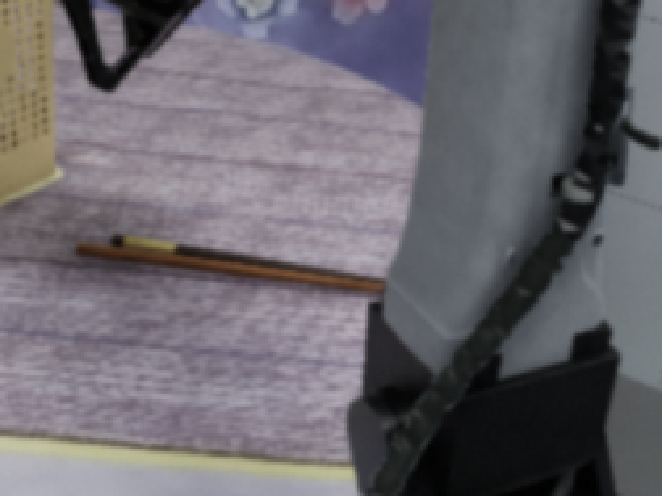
### How far back from the lens is the point at 450,268?
33.8 cm

### How much greater is the camera distance to the point at 644,305 than to the point at 610,45?
158.2 cm

### I'd like to know the distance between the point at 14,389 and the point at 450,268.
32.2 cm

